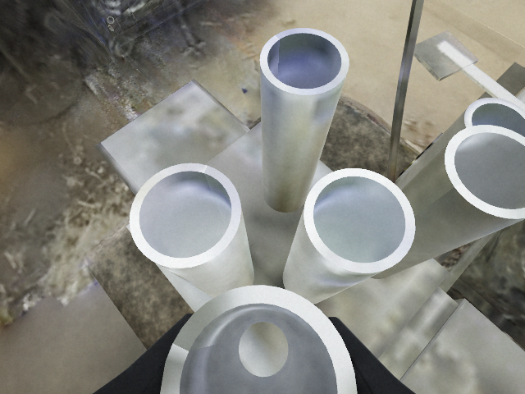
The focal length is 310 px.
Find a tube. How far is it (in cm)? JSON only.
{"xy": [207, 248], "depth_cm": 24.7}
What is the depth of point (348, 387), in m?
0.070
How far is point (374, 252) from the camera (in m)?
0.160
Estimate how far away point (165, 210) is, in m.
0.154
